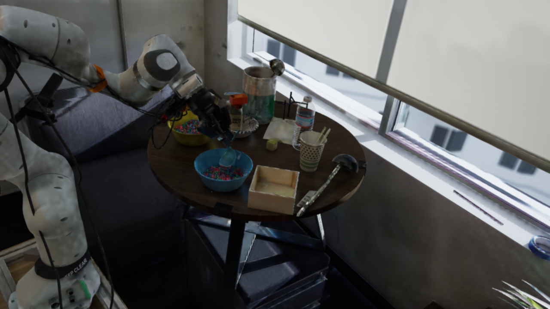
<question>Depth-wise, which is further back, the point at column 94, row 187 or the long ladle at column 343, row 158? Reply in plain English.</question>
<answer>It's the point at column 94, row 187.</answer>
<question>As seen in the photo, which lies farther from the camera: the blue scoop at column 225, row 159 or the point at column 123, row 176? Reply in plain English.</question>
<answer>Probably the point at column 123, row 176.</answer>
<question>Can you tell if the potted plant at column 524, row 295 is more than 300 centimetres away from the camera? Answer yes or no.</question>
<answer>no</answer>
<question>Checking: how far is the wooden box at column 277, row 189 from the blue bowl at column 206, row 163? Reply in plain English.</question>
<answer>About 24 centimetres.</answer>
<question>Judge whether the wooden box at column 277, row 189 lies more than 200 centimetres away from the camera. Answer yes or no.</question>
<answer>no</answer>
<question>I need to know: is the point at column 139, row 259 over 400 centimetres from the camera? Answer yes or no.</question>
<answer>no</answer>
